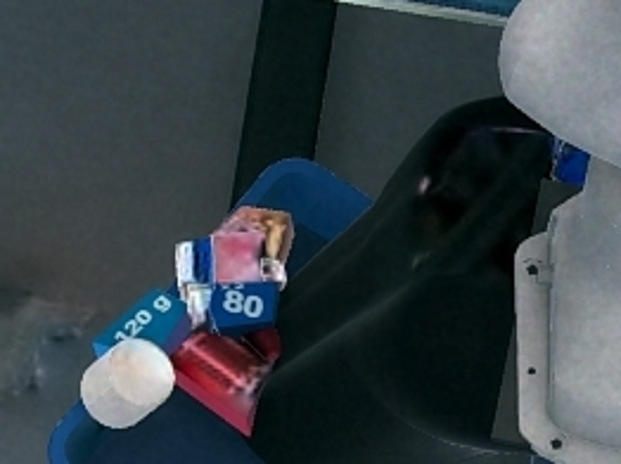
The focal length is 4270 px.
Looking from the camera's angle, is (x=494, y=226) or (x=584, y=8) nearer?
(x=584, y=8)

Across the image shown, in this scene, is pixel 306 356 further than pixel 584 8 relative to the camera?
Yes

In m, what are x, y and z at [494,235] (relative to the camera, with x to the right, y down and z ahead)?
(0.143, 0.003, 3.332)

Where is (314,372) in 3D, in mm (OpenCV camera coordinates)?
(3, 115, 3485)

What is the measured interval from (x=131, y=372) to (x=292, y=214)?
290mm

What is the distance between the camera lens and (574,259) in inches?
117.84

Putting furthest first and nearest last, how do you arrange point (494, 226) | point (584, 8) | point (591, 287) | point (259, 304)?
point (259, 304), point (494, 226), point (591, 287), point (584, 8)

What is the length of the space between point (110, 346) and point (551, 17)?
924 mm

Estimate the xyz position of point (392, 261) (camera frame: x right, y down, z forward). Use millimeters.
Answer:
(65, 24, 3406)

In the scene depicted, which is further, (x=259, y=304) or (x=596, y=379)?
(x=259, y=304)

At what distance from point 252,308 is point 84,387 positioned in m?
0.155

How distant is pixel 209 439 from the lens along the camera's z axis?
3619mm

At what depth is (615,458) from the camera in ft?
9.979

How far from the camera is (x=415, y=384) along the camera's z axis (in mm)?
3343

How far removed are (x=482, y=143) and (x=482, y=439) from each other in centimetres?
23.3

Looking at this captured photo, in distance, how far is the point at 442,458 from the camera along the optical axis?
3.492 metres

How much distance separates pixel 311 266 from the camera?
140.30 inches

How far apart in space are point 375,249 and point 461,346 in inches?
6.23

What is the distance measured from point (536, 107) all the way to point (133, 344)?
850 millimetres

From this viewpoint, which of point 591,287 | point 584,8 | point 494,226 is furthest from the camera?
point 494,226

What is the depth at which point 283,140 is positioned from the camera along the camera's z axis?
390.9cm

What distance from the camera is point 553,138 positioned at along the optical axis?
3361mm

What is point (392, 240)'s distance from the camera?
340.9 cm
